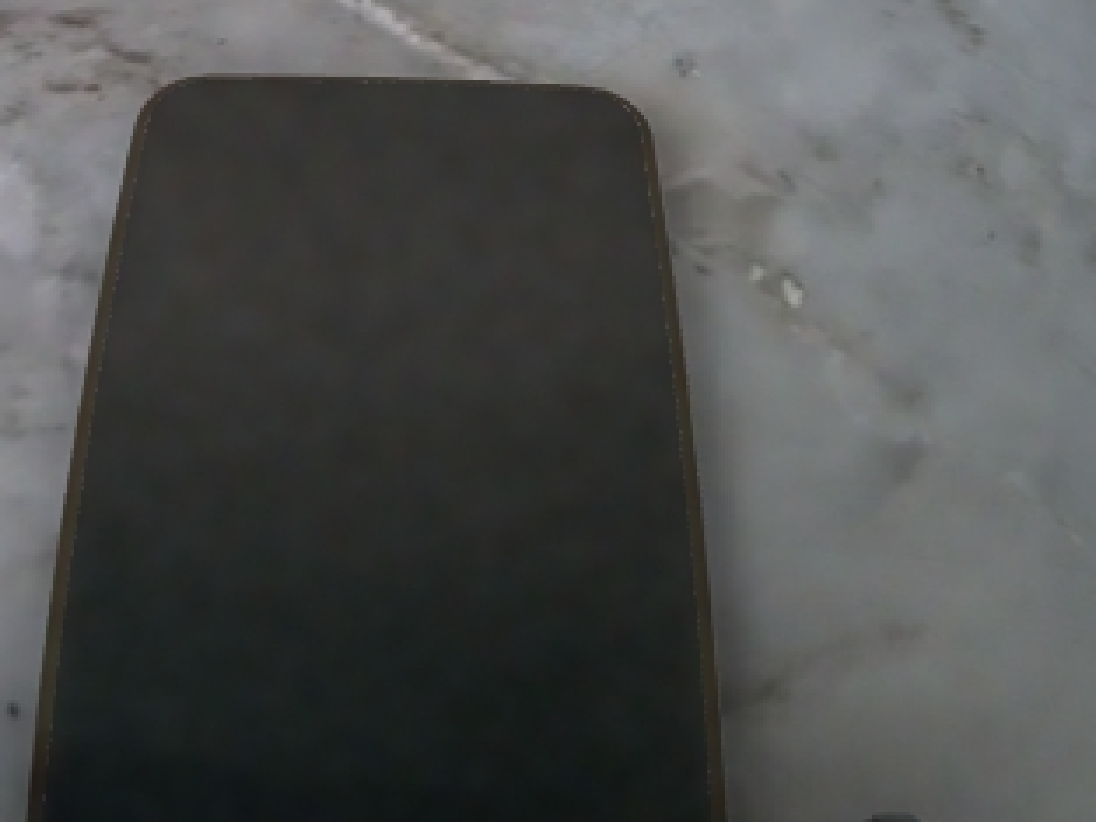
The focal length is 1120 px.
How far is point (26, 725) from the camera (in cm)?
12.3
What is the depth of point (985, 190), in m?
0.171
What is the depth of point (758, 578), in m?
0.137
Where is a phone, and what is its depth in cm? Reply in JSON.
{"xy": [260, 799], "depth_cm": 11.1}
